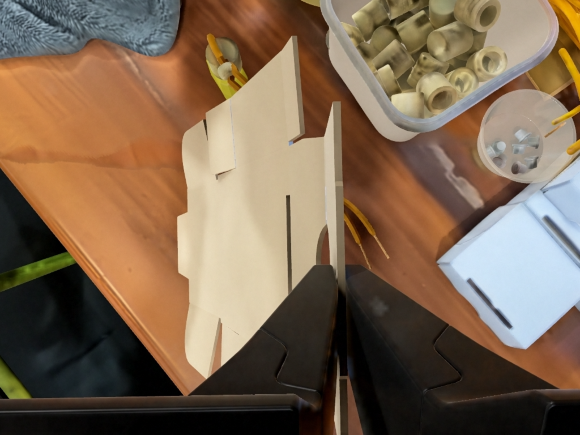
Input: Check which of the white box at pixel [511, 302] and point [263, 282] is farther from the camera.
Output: the white box at pixel [511, 302]
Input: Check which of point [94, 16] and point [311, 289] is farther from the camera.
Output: point [94, 16]
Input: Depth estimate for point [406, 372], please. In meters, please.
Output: roughly 0.063 m
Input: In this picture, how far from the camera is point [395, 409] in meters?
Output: roughly 0.069 m
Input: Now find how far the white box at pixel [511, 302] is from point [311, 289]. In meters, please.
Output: roughly 0.283 m
